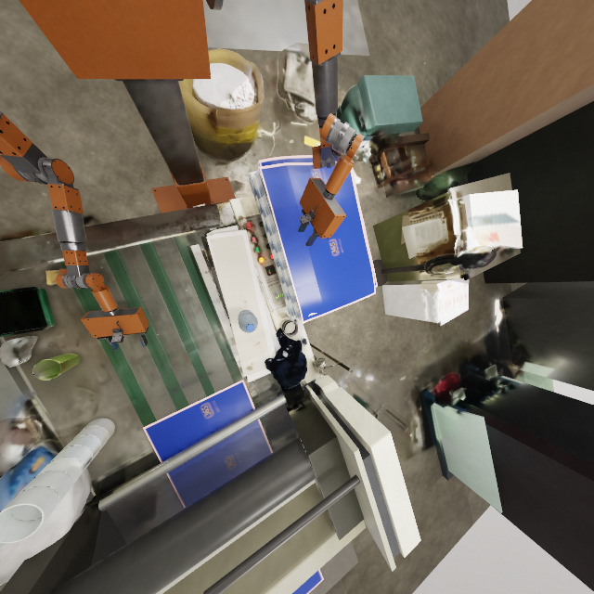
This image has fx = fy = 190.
Please report the distance between the lens and the spot at pixel (96, 316).
(a) 0.427 m
(b) 0.636 m

(b) 0.636 m

Estimate, in the real 3D scene, the distance from the blue rectangular sheet at (211, 411) to the green plastic cup at (42, 370).
(a) 0.652 m
(b) 0.317 m
(c) 0.455 m

(a) 0.652 m

How far from the camera would you say the segmented white cylinder at (44, 480) is?
(a) 0.315 m
(b) 0.566 m

(b) 0.566 m

Would you say the spot at pixel (67, 430) sits under 2 m away from the camera?
(a) Yes
(b) No

(a) Yes

